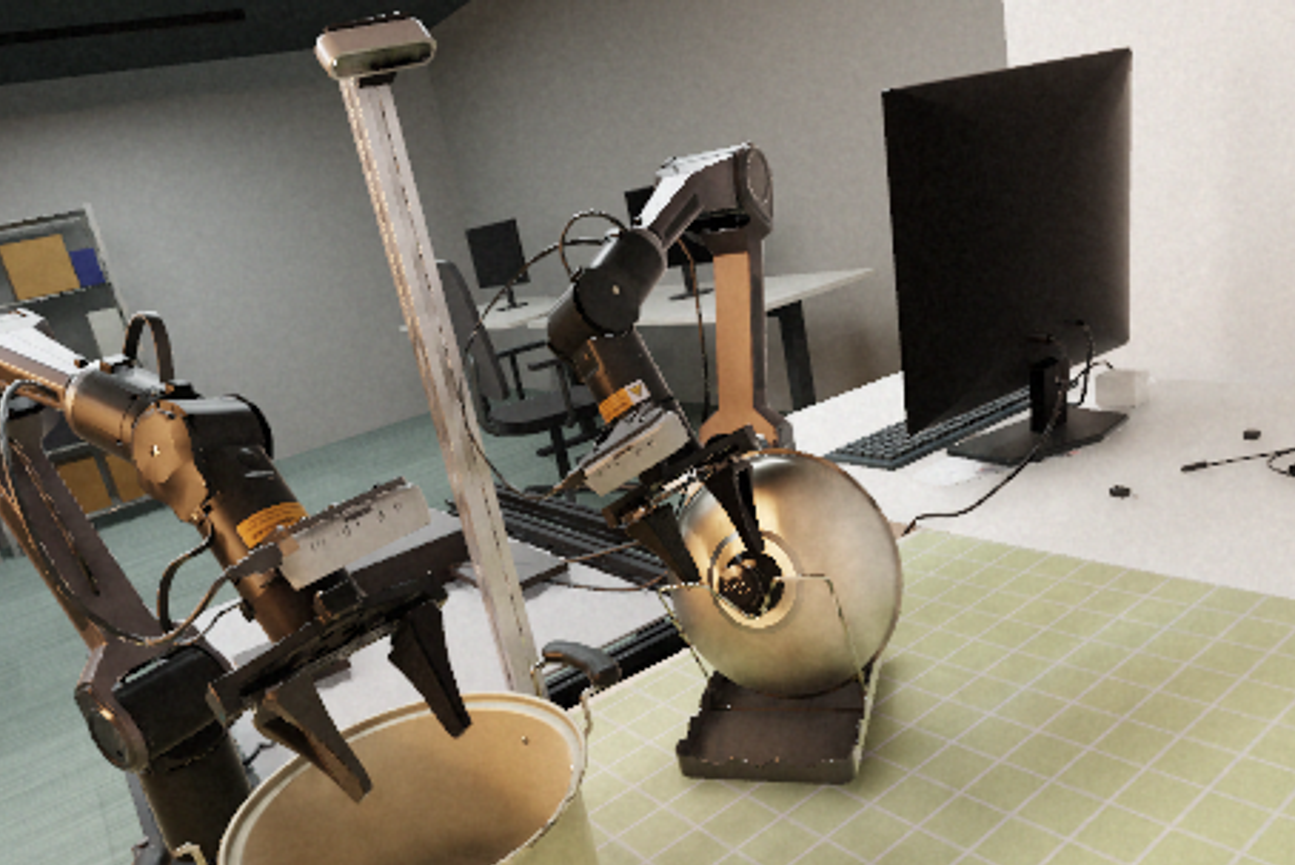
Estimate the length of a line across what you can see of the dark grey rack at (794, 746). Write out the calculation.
Physical size: about 13.8 cm
Opposite edges: (766, 597), (780, 781)
Apparent size = sqrt((780 - 766)^2 + (781 - 597)^2) = 185 px
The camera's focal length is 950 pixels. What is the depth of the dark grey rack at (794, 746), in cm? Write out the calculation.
Distance from the camera = focal length * physical size / apparent size = 950 * 13.8 / 185 = 70.9 cm
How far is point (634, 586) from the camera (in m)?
1.157
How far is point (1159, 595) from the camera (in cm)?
85.6
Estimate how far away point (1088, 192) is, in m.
1.302
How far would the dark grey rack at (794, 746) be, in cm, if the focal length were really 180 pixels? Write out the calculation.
Distance from the camera = focal length * physical size / apparent size = 180 * 13.8 / 185 = 13.4 cm
